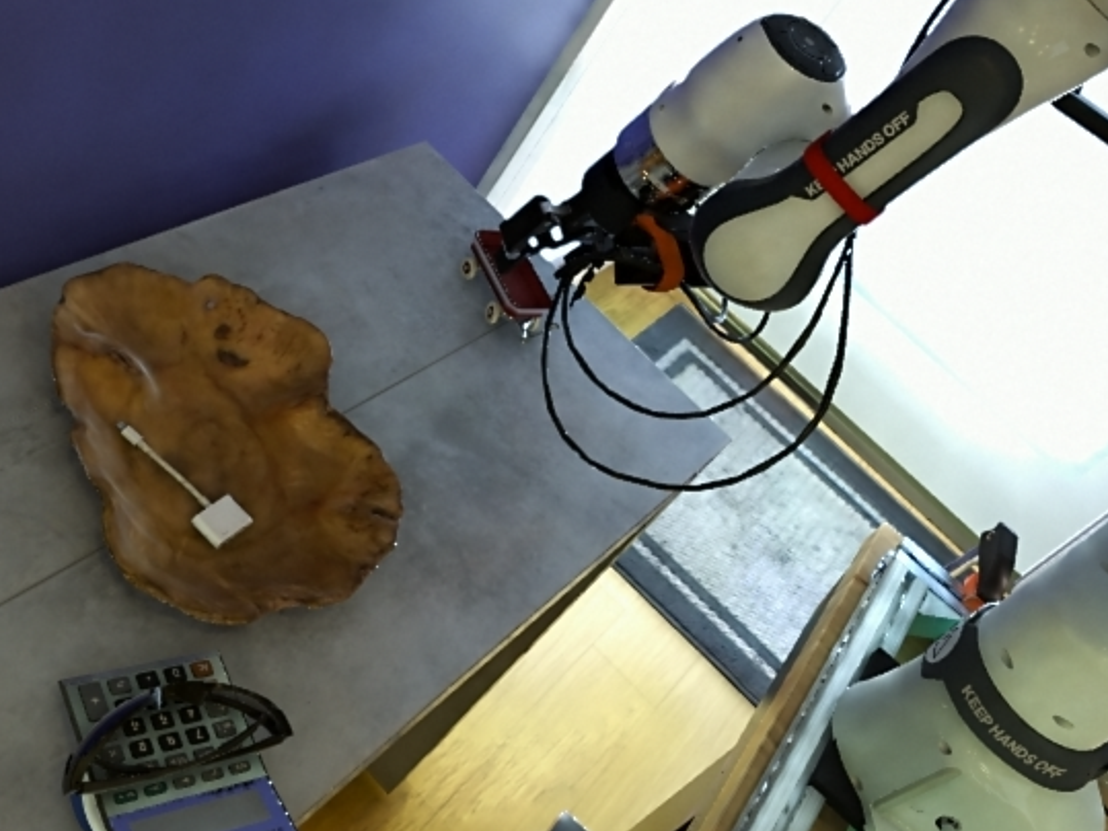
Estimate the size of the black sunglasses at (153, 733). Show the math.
True size: about 11.7 cm
Edges: (72, 754), (273, 702)
Apparent size = sqrt((273 - 72)^2 + (754 - 702)^2) = 208 px
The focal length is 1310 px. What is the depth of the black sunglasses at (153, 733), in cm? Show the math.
Distance = focal length * true size / apparent size = 1310 * 11.7 / 208 = 73.7 cm
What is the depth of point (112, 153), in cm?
101.0
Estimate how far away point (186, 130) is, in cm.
106.9
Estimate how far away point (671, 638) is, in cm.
216.1
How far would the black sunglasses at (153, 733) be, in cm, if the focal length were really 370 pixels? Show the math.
Distance = focal length * true size / apparent size = 370 * 11.7 / 208 = 20.8 cm
